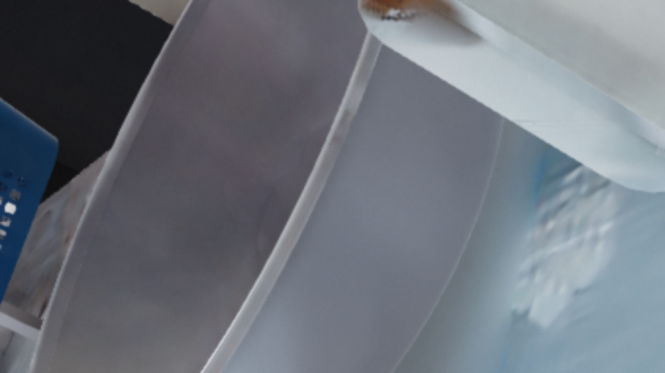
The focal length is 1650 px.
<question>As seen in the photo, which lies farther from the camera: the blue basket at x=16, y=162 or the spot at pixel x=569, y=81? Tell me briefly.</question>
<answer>The blue basket at x=16, y=162 is the more distant one.</answer>
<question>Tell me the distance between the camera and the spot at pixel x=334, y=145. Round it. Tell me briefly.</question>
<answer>Roughly 3 ft from the viewpoint.</answer>
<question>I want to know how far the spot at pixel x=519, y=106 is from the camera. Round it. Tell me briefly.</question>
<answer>The depth is 2 ft.</answer>
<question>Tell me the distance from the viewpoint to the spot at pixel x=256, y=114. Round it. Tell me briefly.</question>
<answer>Approximately 4 ft.</answer>
